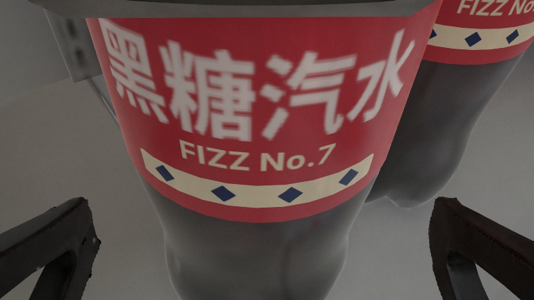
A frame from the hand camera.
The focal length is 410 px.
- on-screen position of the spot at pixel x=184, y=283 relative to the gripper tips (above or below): below
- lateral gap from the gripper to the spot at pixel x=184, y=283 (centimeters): 3.1 to the left
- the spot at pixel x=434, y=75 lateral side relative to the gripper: right
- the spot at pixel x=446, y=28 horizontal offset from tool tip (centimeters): 6.6 to the right
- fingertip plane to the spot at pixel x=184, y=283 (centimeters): 2.2
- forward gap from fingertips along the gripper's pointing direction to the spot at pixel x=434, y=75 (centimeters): 6.8
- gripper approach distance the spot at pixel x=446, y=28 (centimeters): 6.3
